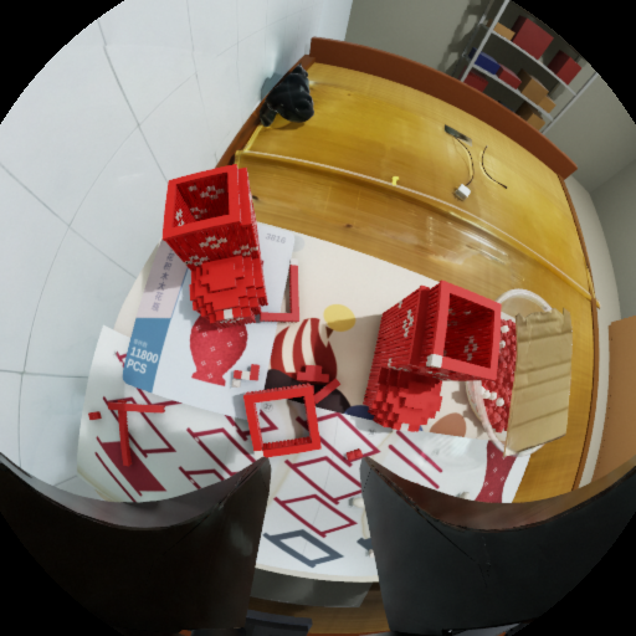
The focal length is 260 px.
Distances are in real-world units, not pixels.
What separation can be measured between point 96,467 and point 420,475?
0.352 meters

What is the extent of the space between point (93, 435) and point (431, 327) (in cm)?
33.9

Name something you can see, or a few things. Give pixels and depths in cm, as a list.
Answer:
- black bag (298, 103): 66.5 cm
- red toy brick model (226, 250): 18.4 cm
- red square brick ring (307, 389): 19.8 cm

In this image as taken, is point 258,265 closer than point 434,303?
No

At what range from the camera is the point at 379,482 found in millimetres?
73

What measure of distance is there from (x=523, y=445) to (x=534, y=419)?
3.0cm

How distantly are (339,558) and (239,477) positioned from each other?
0.232 metres

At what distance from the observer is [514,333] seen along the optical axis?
239mm

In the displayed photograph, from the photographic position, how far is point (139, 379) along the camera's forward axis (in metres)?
0.199

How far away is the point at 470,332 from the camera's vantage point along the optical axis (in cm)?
17.7

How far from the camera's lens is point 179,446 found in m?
0.195

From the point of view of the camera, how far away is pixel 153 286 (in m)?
0.222

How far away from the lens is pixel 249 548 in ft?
0.200

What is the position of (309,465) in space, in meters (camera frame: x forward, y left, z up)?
(0.205, 0.007, -0.133)

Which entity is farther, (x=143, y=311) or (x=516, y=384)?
(x=143, y=311)

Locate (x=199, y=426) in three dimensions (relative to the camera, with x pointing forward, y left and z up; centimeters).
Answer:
(20.2, 10.8, -9.9)

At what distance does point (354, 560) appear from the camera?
0.183m
